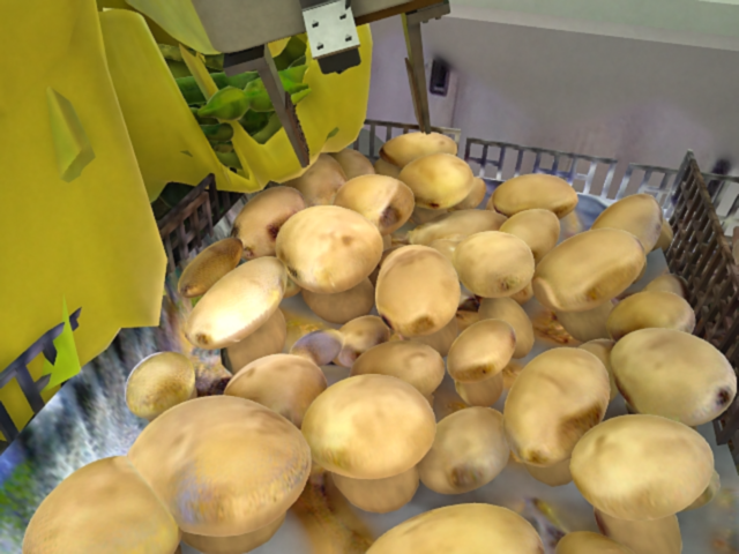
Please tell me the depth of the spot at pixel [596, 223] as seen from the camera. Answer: About 57.1 cm.
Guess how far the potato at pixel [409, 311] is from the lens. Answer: About 40.1 cm.
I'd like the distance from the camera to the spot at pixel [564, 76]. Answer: About 139.4 cm.
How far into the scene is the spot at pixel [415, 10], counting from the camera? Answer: About 32.7 cm.
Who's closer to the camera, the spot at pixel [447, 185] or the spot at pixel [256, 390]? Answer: The spot at pixel [256, 390].
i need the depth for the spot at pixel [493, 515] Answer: About 31.7 cm.
